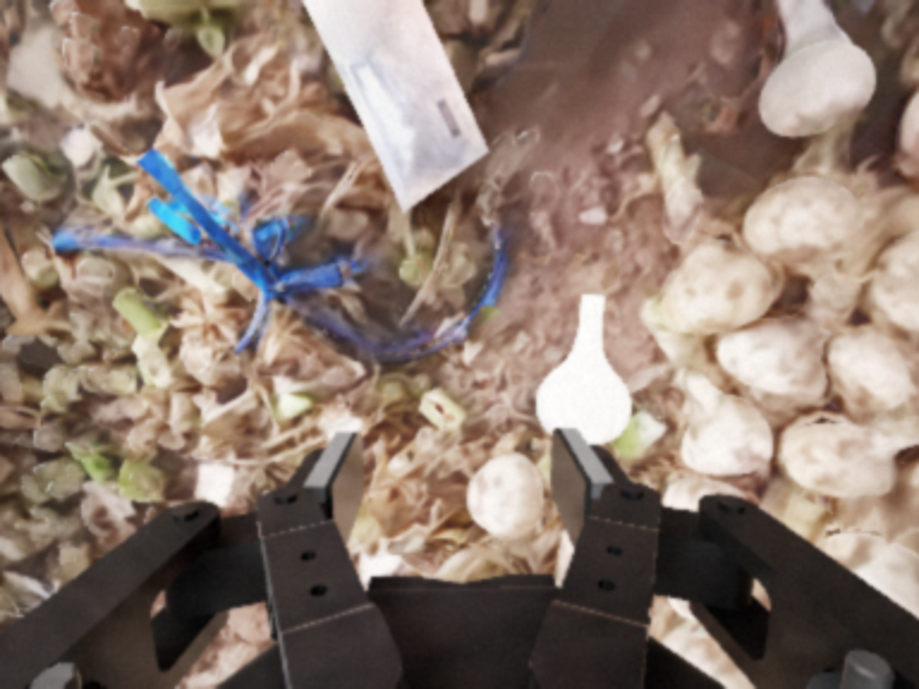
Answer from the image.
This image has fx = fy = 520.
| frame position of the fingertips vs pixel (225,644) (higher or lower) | higher |
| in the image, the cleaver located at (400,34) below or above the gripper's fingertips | above |
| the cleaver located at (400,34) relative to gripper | 1 inch to the left, 6 inches up, 5 inches forward |
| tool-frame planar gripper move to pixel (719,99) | 5 inches to the right, 5 inches up |
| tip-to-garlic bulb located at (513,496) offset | 1 inch to the right, 2 inches down, 4 inches forward |
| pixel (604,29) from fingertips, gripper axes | 3 inches to the right, 7 inches up, 6 inches forward |
